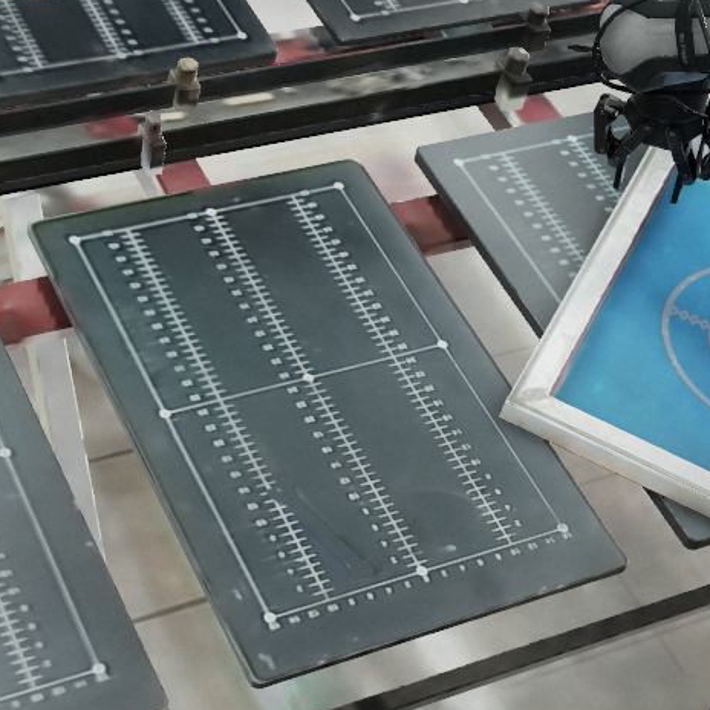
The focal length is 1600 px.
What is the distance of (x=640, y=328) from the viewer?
178.9 cm

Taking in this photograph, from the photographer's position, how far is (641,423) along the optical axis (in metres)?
1.69

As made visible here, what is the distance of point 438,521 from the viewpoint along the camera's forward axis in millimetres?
1556

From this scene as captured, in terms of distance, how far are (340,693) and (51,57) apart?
102.1 centimetres

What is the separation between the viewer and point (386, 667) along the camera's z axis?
2.40m

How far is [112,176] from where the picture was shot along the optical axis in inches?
118.03

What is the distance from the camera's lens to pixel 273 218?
1.79 m

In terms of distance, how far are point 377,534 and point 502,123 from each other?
705 millimetres

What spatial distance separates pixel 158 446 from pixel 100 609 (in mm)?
199

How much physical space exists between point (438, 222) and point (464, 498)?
0.45 m

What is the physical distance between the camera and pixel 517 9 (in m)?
2.15

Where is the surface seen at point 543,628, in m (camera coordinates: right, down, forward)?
(0.295, 0.427, 2.508)

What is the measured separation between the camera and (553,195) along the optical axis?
191.2 centimetres

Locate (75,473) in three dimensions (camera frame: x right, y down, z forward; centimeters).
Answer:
(-33.7, 14.3, 191.7)

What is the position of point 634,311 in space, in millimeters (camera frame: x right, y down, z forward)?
(306, -46, 1805)

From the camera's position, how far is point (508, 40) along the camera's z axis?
2073 millimetres
